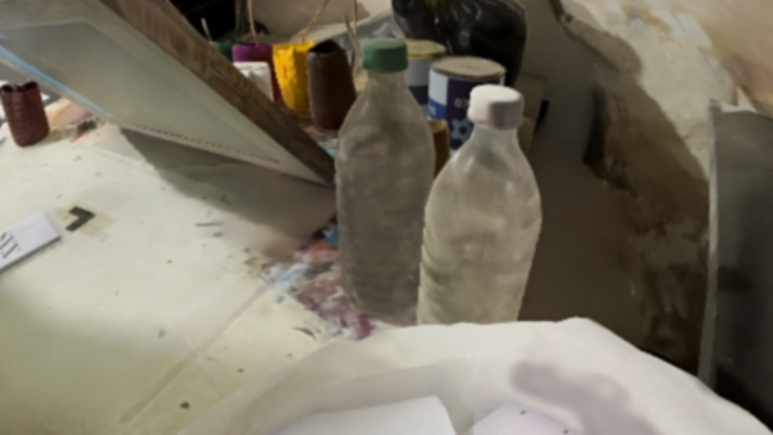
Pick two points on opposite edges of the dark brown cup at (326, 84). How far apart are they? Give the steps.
Actual span ≈ 6.5 cm
Edge pixels: (307, 86), (354, 82)
Span in pixels = √((354 − 307)² + (86 − 82)²) = 47 px
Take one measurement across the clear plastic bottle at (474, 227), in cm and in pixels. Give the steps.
Actual span ≈ 7.0 cm
Edge pixels: (425, 223), (538, 233)
Span in pixels = √((538 − 425)² + (233 − 223)²) = 113 px
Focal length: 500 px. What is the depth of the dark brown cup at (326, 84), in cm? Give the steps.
Depth = focal length × actual span ÷ span in pixels = 500 × 6.5 ÷ 47 = 69.1 cm
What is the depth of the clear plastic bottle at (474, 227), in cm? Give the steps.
Depth = focal length × actual span ÷ span in pixels = 500 × 7.0 ÷ 113 = 31.0 cm
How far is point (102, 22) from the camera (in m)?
0.28
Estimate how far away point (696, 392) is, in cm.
18.0
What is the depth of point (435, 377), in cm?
27.9
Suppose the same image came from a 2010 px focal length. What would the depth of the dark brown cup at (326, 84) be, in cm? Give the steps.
Depth = focal length × actual span ÷ span in pixels = 2010 × 6.5 ÷ 47 = 278.0 cm
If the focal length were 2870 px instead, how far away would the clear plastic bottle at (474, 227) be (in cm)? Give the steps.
Depth = focal length × actual span ÷ span in pixels = 2870 × 7.0 ÷ 113 = 177.8 cm
